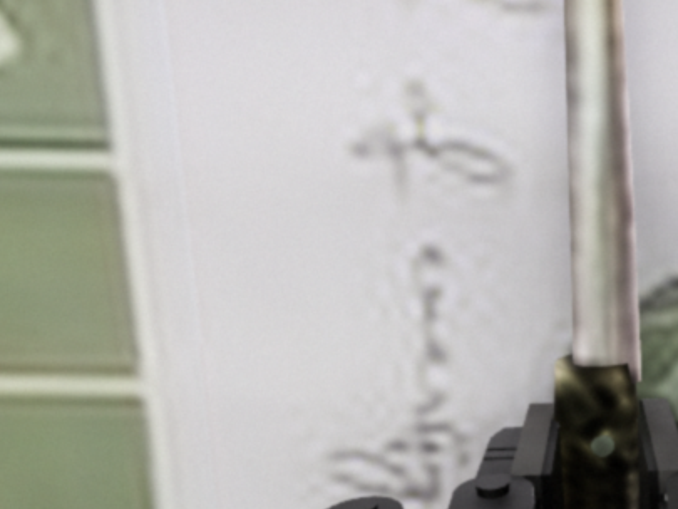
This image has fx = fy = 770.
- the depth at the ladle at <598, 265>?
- 125mm
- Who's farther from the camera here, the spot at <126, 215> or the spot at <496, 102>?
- the spot at <126, 215>
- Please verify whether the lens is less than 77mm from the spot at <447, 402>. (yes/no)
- no
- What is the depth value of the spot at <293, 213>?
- 172mm
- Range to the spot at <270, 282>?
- 177mm
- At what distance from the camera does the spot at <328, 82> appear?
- 166mm
